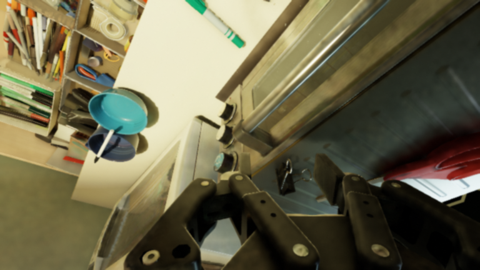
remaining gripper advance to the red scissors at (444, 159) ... 2 in.
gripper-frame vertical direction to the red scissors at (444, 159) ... Down.
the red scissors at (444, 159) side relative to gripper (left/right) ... Right.
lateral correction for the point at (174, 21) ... 6 in to the left.
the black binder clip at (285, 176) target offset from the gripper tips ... 1 in to the right, 2 in down, 2 in forward.
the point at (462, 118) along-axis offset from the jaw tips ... 2 in.
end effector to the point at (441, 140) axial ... 3 in.
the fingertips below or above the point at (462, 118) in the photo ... Below.
